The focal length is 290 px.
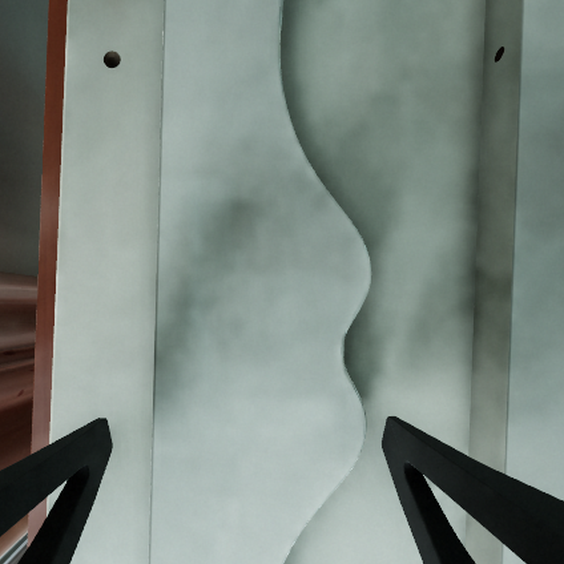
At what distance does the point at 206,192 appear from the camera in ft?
0.356

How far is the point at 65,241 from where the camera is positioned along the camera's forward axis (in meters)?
0.119

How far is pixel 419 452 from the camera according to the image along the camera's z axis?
83 mm

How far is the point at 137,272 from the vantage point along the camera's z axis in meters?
0.121

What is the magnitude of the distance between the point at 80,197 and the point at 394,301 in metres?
0.145

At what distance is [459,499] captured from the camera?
68 millimetres

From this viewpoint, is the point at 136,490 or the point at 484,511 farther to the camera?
the point at 136,490

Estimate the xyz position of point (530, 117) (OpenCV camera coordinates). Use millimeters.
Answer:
(91, -59, 123)

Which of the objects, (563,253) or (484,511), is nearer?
(484,511)

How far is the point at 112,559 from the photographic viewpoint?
0.106 meters

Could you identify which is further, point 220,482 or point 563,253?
point 563,253

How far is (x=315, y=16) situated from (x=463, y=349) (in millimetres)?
159

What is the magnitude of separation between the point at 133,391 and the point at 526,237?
168 mm

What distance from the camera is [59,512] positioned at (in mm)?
69

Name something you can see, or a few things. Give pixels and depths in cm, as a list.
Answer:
- wavy panel [291,431]: 10.2 cm

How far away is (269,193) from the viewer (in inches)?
4.36

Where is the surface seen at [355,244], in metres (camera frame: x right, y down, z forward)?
(0.026, -0.012, 0.112)

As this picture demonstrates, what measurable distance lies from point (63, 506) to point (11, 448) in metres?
0.411
